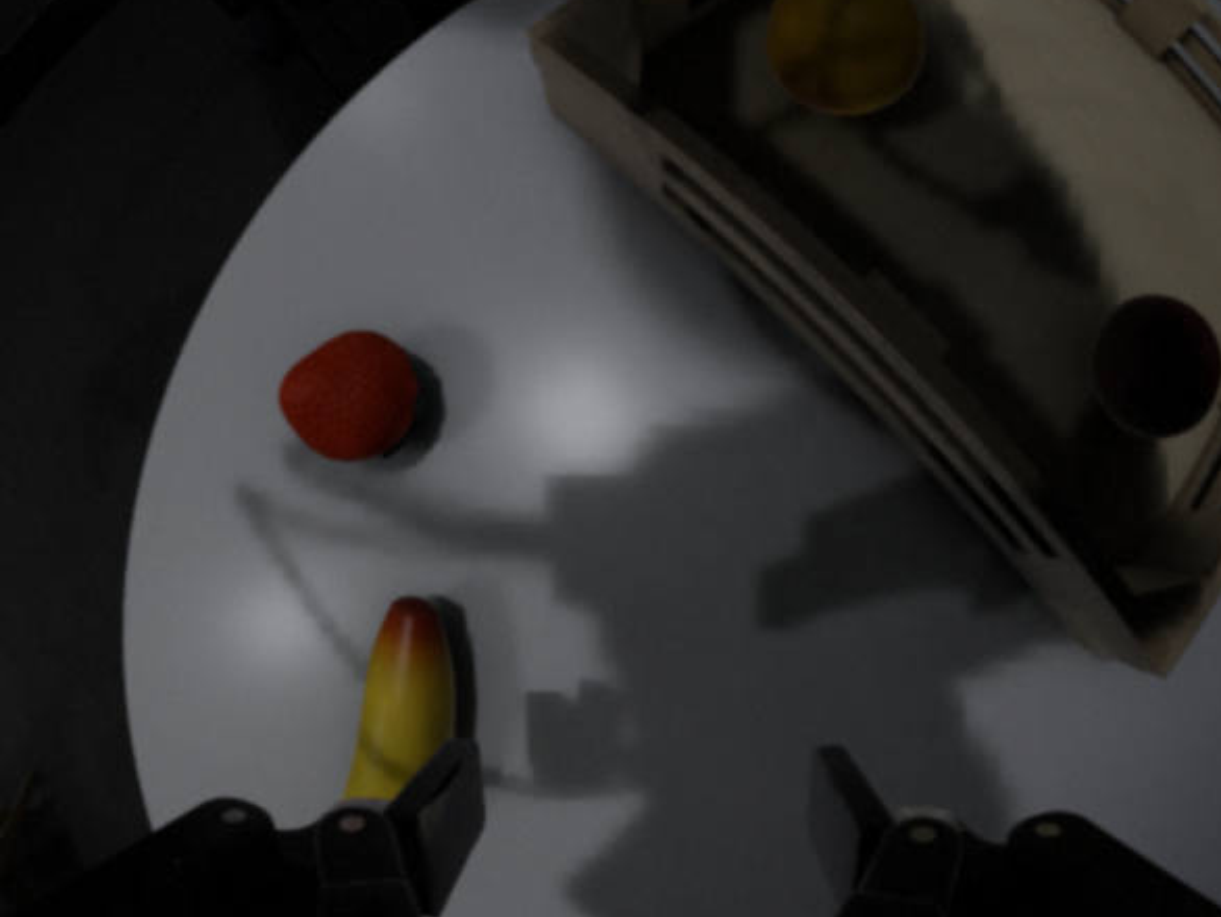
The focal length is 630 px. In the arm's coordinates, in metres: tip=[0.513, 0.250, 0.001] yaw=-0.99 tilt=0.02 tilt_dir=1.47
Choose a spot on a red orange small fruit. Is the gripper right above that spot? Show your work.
Red orange small fruit: pixel (344, 382)
Going straight down, the gripper lands at: (656, 667)
Gap right in the image ≈ -0.094 m
Gap up in the image ≈ 0.094 m
Image right, in the arm's axes = (cos(yaw), sin(yaw)) = (cos(-0.99), sin(-0.99)) = (0.549, -0.836)
Image up, in the arm's axes = (-sin(yaw), cos(yaw)) = (0.836, 0.549)
Move = gap right × image right + gap up × image up = -0.094 × (0.549, -0.836) + 0.094 × (0.836, 0.549) = (0.027, 0.130) m
Goal = tip + move = (0.513, 0.250) + (0.027, 0.130) = (0.540, 0.380) m
Distance to move = √(0.027² + 0.130²) = 0.133 m
Lined up (within 0.02 m)? 0.133 ≥ 0.02, so no
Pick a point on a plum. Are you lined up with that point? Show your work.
Plum: pixel (1147, 378)
Going straight down, the gripper lands at: (656, 667)
Gap right in the image ≈ 0.164 m
Gap up in the image ≈ 0.095 m
Image right, in the arm's axes = (cos(yaw), sin(yaw)) = (cos(-0.99), sin(-0.99)) = (0.549, -0.836)
Image up, in the arm's axes = (-sin(yaw), cos(yaw)) = (0.836, 0.549)
Move = gap right × image right + gap up × image up = 0.164 × (0.549, -0.836) + 0.095 × (0.836, 0.549) = (0.169, -0.085) m
Goal = tip + move = (0.513, 0.250) + (0.169, -0.085) = (0.682, 0.165) m
Distance to move = √(0.169² + (-0.085)²) = 0.189 m
Lined up (within 0.02 m)? 0.189 ≥ 0.02, so no
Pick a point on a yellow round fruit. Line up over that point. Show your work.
Yellow round fruit: pixel (817, 30)
Going straight down, the gripper lands at: (656, 667)
Gap right in the image ≈ 0.054 m
Gap up in the image ≈ 0.208 m
Image right, in the arm's axes = (cos(yaw), sin(yaw)) = (cos(-0.99), sin(-0.99)) = (0.549, -0.836)
Image up, in the arm's axes = (-sin(yaw), cos(yaw)) = (0.836, 0.549)
Move = gap right × image right + gap up × image up = 0.054 × (0.549, -0.836) + 0.208 × (0.836, 0.549) = (0.204, 0.069) m
Goal = tip + move = (0.513, 0.250) + (0.204, 0.069) = (0.717, 0.319) m
Distance to move = √(0.204² + 0.069²) = 0.215 m
Lined up to begin with (within 0.02 m)? 0.215 ≥ 0.02, so no
